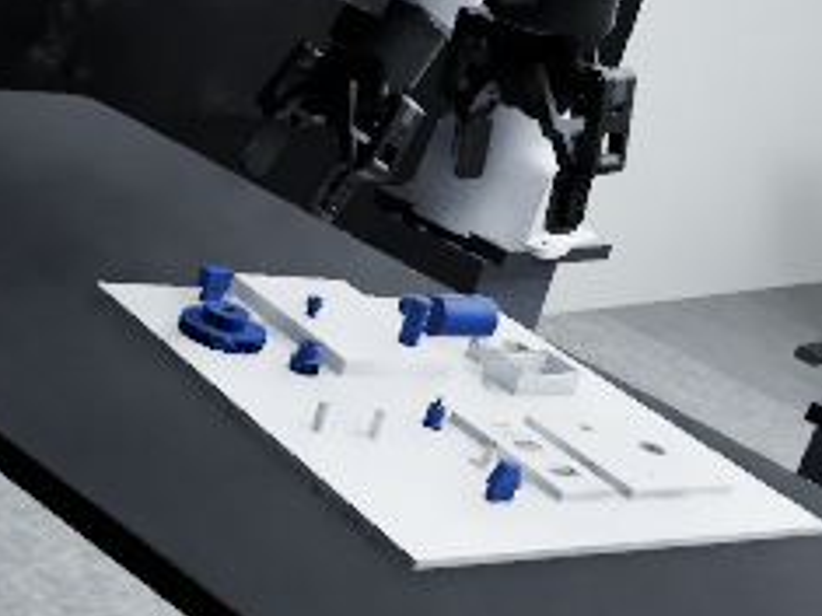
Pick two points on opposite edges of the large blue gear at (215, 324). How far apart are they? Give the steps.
Actual size ≈ 6.2 cm
Opposite edges: (178, 315), (265, 336)
Size in the image = √((265 − 178)² + (336 − 315)²) = 89 px
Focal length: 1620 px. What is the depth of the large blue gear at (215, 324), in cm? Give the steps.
Depth = focal length × actual size / size in the image = 1620 × 6.2 / 89 = 112.9 cm
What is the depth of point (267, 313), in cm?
119.2
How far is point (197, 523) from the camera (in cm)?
87.1
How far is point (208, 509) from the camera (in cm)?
89.1
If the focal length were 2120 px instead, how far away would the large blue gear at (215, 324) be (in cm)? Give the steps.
Depth = focal length × actual size / size in the image = 2120 × 6.2 / 89 = 147.7 cm
